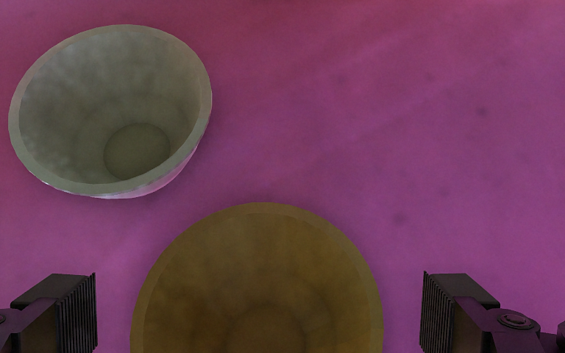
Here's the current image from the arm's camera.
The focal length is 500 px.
Comparing how far the spot at (487, 325) and the spot at (402, 192) are from the camera, the farther is the spot at (402, 192).
Between the spot at (112, 267) and the spot at (444, 48), the one lying at greater depth is the spot at (444, 48).
When the spot at (44, 164) and the spot at (150, 70) are compared by camera distance, the farther is the spot at (150, 70).
